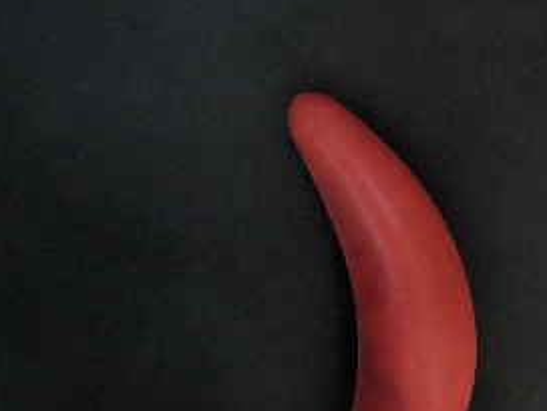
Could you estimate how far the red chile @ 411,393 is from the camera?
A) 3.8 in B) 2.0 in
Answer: A
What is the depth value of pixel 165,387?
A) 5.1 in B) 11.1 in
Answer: A
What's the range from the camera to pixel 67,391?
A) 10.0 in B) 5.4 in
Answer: B
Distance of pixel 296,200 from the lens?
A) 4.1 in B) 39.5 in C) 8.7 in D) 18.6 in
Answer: A
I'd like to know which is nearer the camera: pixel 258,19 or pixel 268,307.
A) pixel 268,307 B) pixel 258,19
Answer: B
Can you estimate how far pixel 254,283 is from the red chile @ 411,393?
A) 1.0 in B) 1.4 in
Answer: B
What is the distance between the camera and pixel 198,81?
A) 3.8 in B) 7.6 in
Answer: A
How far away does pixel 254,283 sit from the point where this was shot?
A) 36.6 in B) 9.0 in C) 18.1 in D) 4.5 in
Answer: D
